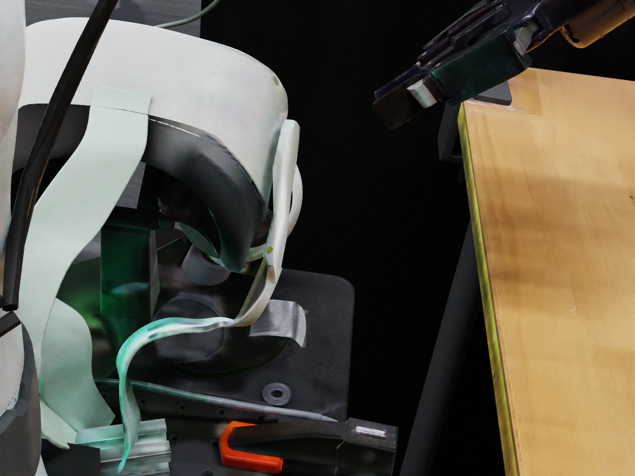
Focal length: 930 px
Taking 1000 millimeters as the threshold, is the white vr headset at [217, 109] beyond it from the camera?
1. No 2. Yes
1. No
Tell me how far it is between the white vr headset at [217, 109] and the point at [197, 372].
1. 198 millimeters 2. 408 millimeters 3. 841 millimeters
1. 198 millimeters
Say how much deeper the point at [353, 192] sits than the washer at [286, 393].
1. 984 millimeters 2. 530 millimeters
2. 530 millimeters
